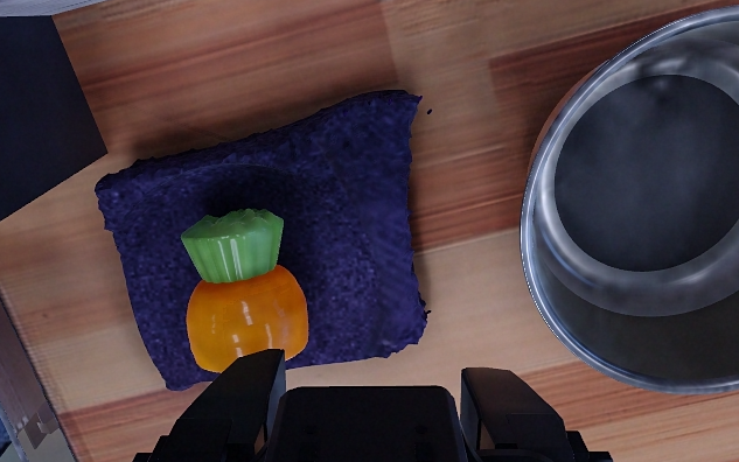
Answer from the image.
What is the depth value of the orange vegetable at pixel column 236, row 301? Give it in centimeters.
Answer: 19.5
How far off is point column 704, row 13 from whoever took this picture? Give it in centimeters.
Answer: 17.2
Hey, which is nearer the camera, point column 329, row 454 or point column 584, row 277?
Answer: point column 329, row 454
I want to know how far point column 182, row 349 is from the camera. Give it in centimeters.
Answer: 23.8
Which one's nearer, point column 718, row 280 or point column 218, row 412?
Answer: point column 218, row 412
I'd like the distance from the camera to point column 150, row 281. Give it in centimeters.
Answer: 23.0
